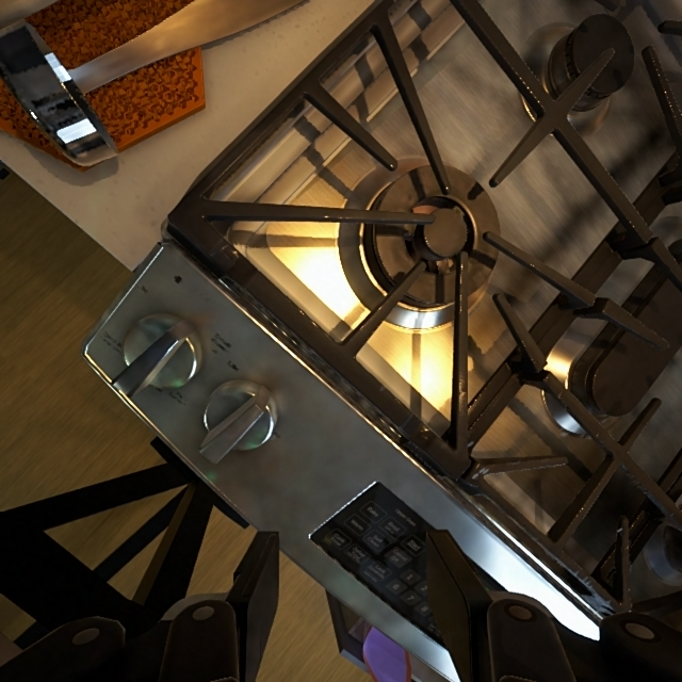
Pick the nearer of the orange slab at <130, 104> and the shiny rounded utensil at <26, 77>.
shiny rounded utensil
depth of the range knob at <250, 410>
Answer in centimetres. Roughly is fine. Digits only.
22
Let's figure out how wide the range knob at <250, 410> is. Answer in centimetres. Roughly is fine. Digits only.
5
